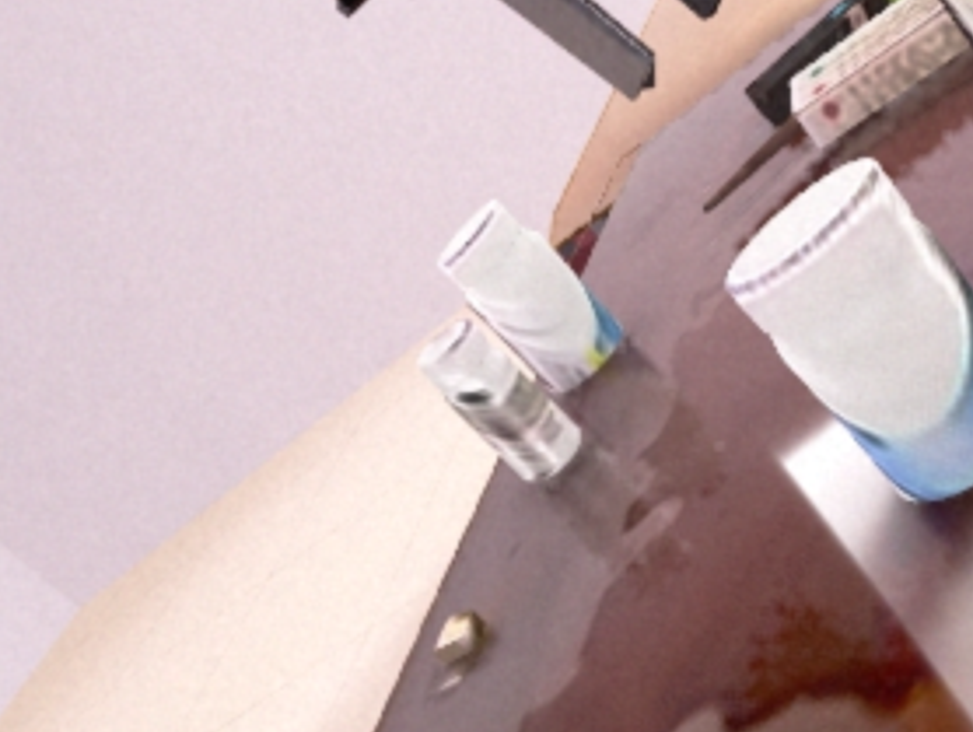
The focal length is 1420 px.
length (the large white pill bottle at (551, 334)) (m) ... 0.062
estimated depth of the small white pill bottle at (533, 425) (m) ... 0.558
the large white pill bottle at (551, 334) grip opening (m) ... 0.043
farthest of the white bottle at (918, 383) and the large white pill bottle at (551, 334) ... large white pill bottle
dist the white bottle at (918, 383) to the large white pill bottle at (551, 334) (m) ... 0.321
